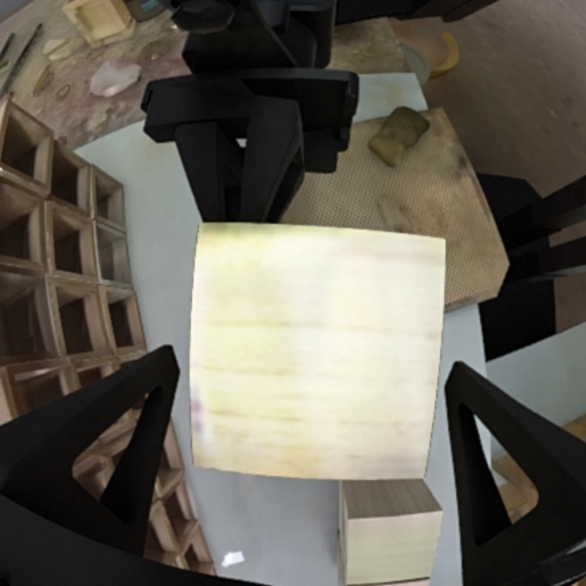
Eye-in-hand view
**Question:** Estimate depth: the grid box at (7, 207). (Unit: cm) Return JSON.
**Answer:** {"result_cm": 24.9}

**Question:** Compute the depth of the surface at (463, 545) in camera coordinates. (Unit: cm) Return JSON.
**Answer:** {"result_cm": 7.1}

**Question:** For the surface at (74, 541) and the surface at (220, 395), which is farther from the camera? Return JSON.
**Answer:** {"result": "surface at (220, 395)"}

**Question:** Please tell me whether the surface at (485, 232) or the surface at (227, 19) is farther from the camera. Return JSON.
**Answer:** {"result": "surface at (485, 232)"}

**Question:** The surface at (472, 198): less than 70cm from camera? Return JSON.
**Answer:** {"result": true}

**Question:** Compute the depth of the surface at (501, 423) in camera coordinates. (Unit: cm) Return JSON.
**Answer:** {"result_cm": 6.6}

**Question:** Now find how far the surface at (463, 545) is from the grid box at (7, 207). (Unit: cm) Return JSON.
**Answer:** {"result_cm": 43.7}

